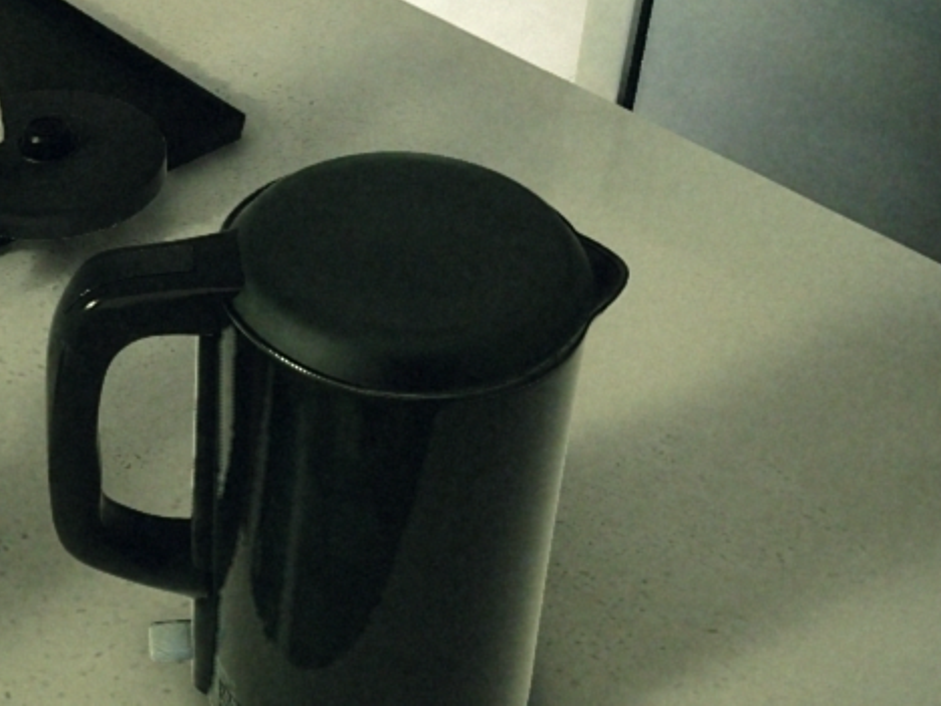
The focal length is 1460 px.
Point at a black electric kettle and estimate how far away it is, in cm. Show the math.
Location: (352, 411)
Edge pixels: (46, 428), (570, 428)
Size in pixels = 570 - 46 = 524 px
Real size ≈ 18.1 cm
Depth = focal length × real size / size in pixels = 1460 × 18.1 / 524 = 50.4 cm
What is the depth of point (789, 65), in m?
2.30
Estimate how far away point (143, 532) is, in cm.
57.2
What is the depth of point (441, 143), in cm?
97.7
